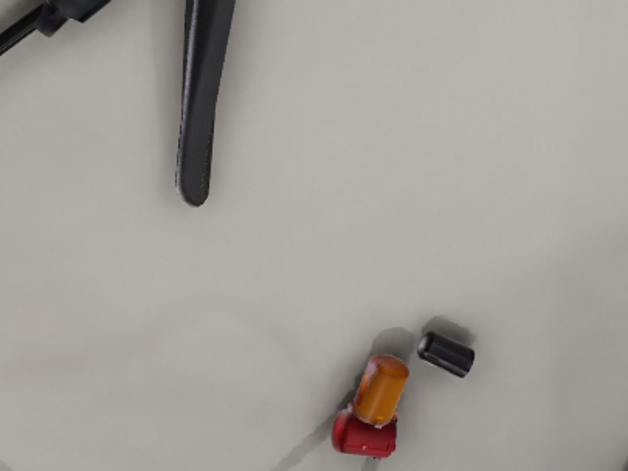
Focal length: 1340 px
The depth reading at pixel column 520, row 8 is 11.7 in.
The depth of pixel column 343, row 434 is 12.8 in.
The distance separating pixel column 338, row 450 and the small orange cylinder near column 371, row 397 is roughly 0.6 in.
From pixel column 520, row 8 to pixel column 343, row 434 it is 4.3 in.
